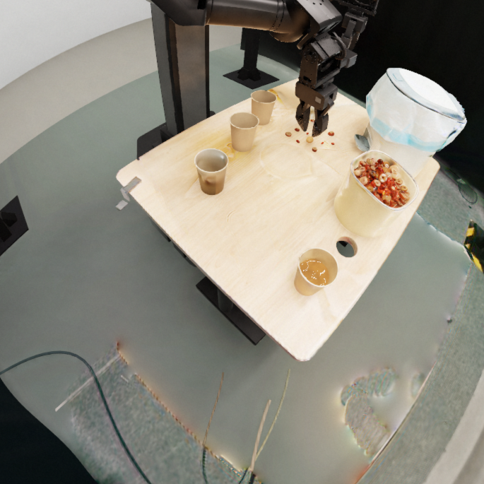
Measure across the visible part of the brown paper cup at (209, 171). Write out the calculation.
True size ≈ 5.9 cm
Opposite edges: (197, 171), (226, 171)
Size in pixels = 226 - 197 = 29 px
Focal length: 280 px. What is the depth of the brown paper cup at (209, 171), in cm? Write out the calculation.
Depth = focal length · true size / size in pixels = 280 · 5.9 / 29 = 57.0 cm
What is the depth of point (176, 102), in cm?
78.7
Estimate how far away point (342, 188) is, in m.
0.55
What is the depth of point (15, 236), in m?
1.11
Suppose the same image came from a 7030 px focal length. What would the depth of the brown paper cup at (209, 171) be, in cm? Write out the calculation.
Depth = focal length · true size / size in pixels = 7030 · 5.9 / 29 = 1430.2 cm
